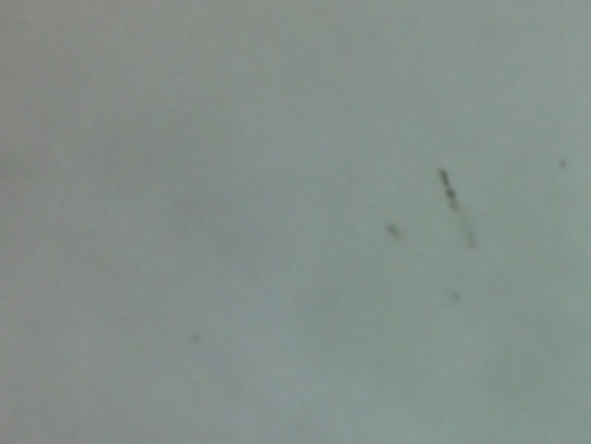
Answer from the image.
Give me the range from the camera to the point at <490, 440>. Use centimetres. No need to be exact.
Its depth is about 31 cm.
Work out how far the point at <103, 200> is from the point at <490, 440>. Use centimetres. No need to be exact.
Approximately 7 cm.
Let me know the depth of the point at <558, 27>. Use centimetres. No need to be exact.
About 35 cm.
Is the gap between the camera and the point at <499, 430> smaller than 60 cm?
yes
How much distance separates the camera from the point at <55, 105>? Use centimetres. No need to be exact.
Looks like 31 cm.
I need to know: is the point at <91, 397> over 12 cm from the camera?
yes
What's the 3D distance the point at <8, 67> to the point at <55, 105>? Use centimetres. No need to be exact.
About 1 cm apart.
